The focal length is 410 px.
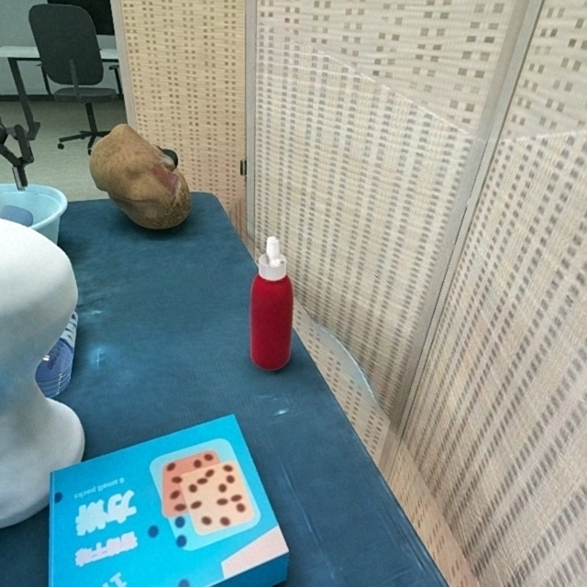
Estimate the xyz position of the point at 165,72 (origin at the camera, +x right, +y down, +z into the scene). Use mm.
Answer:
(-404, -697, 1284)

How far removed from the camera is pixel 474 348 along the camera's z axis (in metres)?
0.514

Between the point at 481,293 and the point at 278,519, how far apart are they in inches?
13.83

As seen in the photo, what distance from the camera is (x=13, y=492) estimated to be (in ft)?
1.173

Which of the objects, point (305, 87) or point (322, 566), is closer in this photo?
point (322, 566)

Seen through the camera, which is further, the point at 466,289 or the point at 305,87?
the point at 305,87

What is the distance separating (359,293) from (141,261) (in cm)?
41.7

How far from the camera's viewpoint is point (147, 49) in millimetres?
1265

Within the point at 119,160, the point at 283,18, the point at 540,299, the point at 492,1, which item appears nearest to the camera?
the point at 540,299

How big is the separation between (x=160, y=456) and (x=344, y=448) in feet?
0.639

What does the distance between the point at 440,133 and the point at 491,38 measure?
0.400 ft

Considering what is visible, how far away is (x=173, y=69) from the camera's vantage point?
1270 mm

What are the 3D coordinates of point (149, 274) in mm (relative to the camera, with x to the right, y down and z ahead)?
(-254, -33, 716)

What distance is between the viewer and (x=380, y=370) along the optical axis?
0.834 meters

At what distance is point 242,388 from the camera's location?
0.511m

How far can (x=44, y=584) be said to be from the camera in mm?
329

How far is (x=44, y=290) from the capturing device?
0.969 ft

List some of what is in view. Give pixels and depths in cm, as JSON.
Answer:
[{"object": "red bottle", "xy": [271, 327], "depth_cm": 49.3}]
